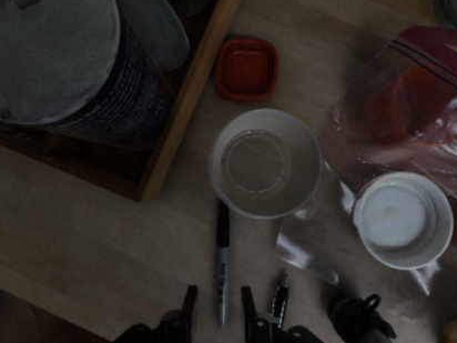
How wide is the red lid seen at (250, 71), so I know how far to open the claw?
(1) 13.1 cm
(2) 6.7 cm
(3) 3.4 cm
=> (2) 6.7 cm
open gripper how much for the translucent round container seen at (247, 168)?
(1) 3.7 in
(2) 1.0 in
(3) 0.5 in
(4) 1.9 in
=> (1) 3.7 in
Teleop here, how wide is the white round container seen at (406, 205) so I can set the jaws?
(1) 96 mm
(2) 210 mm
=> (1) 96 mm
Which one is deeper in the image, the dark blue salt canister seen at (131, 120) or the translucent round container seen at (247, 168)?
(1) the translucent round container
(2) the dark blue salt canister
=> (1) the translucent round container
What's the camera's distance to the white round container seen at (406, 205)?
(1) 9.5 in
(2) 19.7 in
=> (1) 9.5 in
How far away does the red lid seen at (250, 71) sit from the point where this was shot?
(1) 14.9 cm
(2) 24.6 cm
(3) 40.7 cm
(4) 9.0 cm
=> (2) 24.6 cm
